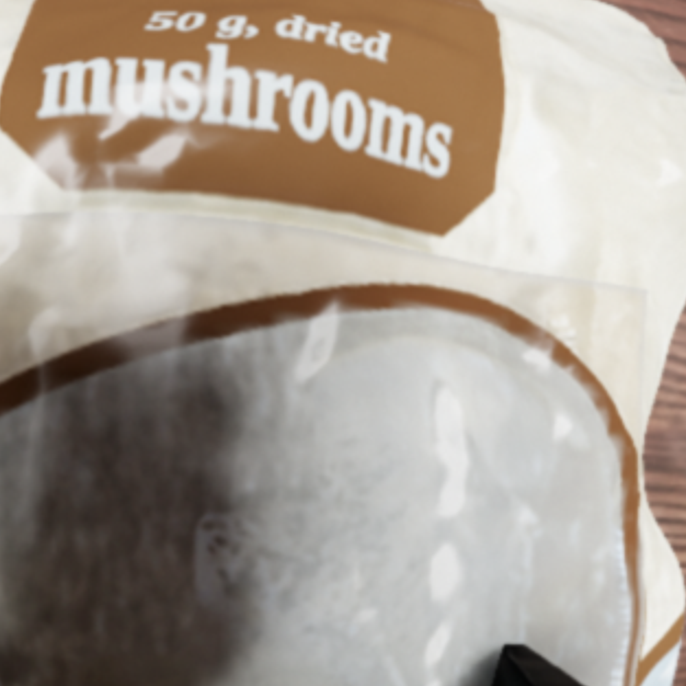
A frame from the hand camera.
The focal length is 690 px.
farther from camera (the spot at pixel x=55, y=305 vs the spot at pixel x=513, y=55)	spot at pixel x=513, y=55
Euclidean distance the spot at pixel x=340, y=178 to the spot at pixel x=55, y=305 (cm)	3.8
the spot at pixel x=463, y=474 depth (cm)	9.0
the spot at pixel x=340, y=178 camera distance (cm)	8.6
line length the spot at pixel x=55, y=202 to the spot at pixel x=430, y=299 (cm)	4.9
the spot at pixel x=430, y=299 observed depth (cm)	9.3
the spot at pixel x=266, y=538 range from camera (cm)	8.1
